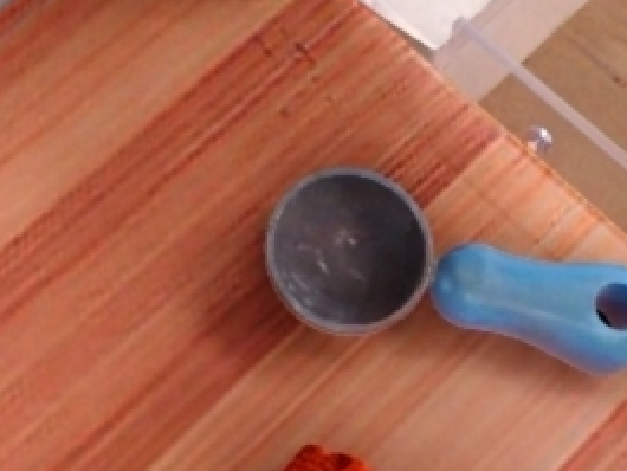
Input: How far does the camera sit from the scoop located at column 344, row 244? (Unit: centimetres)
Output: 25.7 cm
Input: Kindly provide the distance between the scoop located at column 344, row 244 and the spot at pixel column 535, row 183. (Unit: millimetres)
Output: 48 mm
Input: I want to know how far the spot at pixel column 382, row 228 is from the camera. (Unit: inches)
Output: 10.0 in
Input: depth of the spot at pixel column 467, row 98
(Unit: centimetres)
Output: 27.3 cm
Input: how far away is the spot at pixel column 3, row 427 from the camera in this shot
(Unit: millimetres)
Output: 244 mm
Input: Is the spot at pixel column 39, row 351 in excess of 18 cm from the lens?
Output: Yes
